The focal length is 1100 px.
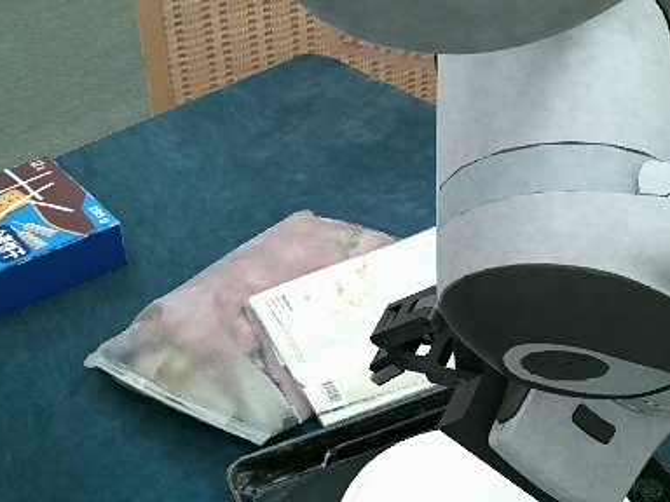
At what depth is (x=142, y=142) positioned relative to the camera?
125.5cm

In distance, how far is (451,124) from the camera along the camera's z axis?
427 mm

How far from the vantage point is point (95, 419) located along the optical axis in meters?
0.887

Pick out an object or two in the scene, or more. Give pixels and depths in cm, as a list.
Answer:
- plastic bag (163,352): 91.3 cm
- blue snack box (70,234): 101.8 cm

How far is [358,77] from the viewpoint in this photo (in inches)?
53.50

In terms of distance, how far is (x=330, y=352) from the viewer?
90.3cm

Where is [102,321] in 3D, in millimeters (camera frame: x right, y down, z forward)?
(-210, 64, 990)

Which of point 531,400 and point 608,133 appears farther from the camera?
point 531,400

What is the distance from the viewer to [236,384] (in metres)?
0.879

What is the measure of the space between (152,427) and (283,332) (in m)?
0.133

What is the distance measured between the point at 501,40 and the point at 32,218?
884 millimetres

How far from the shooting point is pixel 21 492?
0.826 meters

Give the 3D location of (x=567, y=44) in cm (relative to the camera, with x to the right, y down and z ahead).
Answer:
(8.6, -7.7, 40.7)

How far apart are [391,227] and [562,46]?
684mm

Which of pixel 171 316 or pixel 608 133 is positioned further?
pixel 171 316

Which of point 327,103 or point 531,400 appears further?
point 327,103

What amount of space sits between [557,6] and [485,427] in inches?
12.53

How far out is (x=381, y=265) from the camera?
98.0 centimetres
